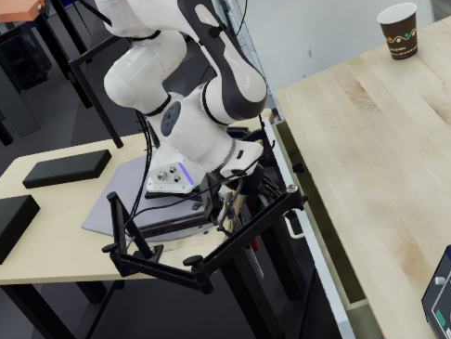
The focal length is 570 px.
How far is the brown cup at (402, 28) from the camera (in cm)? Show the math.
True size ≈ 12.8 cm
Endpoints: (394, 5), (413, 55)
Size in pixels = √((413 − 394)² + (55 − 5)²) = 53 px
Distance = focal length × true size / size in pixels = 570 × 12.8 / 53 = 137.7 cm
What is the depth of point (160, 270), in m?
1.042
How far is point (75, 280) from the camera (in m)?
1.553
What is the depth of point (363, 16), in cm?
254.8
